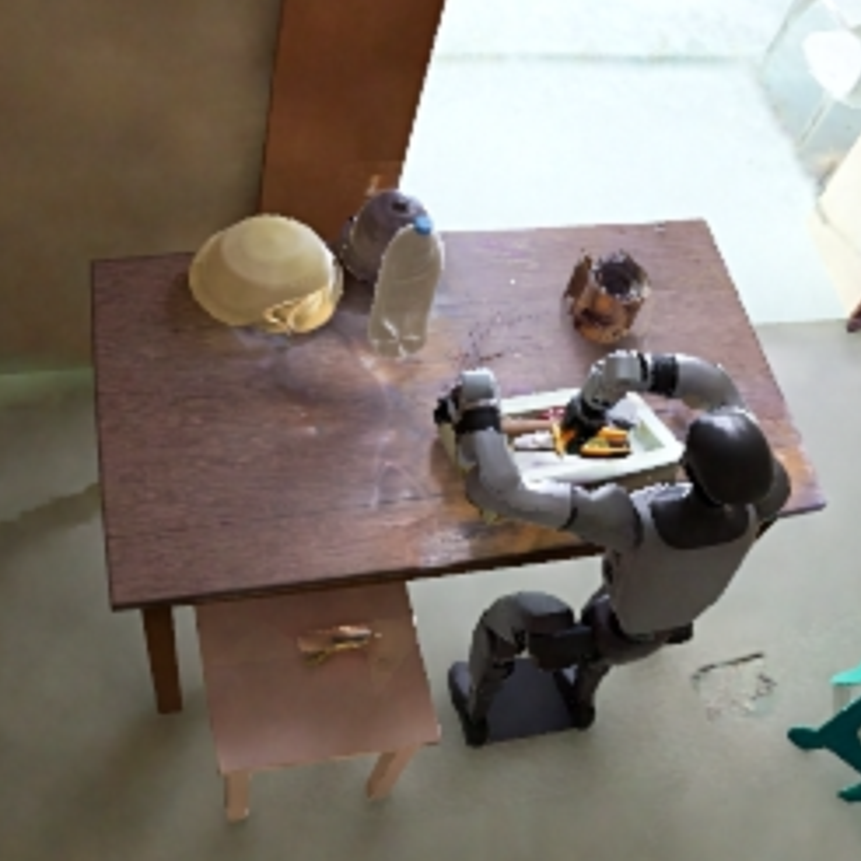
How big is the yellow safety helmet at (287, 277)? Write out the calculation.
Physical size ~ 27.6 cm
Edge pixels: (196, 256), (342, 291)
Size in pixels = sqrt((342 - 196)**2 + (291 - 256)**2) = 150 px
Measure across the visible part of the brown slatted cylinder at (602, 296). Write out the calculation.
Physical size ~ 17.7 cm
Edge pixels: (583, 335), (625, 252)
Size in pixels = sqrt((625 - 583)**2 + (335 - 252)**2) = 93 px
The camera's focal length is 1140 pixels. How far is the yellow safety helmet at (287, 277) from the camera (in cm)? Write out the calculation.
Distance = focal length * physical size / size in pixels = 1140 * 27.6 / 150 = 209.8 cm
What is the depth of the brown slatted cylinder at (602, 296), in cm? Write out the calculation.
Distance = focal length * physical size / size in pixels = 1140 * 17.7 / 93 = 217.0 cm
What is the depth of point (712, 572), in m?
1.722
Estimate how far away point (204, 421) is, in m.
1.872
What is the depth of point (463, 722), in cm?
247.3
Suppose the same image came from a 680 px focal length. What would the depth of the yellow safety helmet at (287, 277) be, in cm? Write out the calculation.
Distance = focal length * physical size / size in pixels = 680 * 27.6 / 150 = 125.1 cm
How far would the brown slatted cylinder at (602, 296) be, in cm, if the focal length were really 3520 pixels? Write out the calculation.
Distance = focal length * physical size / size in pixels = 3520 * 17.7 / 93 = 669.9 cm
